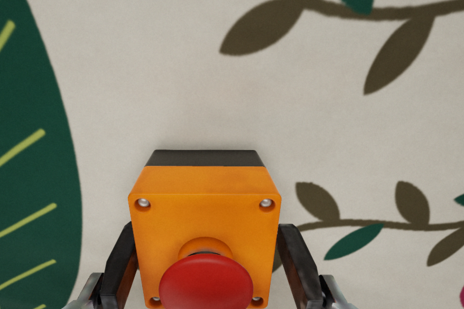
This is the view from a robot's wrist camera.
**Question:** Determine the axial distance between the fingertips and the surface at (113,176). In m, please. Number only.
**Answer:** 0.033

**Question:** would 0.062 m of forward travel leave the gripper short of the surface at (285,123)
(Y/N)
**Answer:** N

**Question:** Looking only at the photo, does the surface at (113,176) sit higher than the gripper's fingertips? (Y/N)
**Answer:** Y

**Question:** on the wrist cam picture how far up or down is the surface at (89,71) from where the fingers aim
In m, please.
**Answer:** up: 0.089

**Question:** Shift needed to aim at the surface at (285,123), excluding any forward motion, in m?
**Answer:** right: 0.048 and up: 0.058

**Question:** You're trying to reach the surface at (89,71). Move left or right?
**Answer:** left

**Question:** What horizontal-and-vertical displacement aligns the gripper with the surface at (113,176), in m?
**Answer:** left: 0.067 and up: 0.021

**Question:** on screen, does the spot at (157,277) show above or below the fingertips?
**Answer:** below

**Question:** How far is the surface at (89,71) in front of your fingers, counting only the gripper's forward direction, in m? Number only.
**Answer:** 0.033

